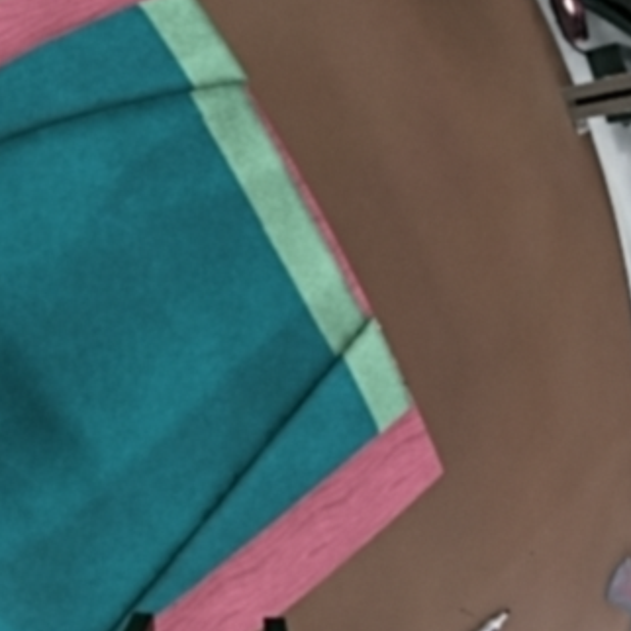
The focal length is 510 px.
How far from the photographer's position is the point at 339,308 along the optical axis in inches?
10.48

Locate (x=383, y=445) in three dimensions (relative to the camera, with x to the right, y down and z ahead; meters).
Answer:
(0.040, 0.075, 0.292)

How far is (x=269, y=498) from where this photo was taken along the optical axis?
0.247 metres

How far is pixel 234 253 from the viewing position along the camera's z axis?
237mm

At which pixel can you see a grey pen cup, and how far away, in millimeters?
(628, 586), 658 millimeters

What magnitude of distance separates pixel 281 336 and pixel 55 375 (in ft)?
0.354

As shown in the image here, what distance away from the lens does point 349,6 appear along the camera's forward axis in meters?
0.385

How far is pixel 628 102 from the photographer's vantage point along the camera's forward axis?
461 millimetres

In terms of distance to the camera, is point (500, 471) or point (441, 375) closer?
point (441, 375)

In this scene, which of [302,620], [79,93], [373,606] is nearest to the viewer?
[79,93]

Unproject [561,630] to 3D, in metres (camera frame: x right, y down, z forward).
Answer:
(0.404, 0.457, 0.629)

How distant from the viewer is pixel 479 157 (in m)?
0.457

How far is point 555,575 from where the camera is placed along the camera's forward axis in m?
0.588

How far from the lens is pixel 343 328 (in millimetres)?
268

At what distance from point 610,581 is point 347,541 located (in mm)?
697

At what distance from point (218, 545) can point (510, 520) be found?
1.327ft

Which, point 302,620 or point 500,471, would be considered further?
point 500,471

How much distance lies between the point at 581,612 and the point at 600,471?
0.260m
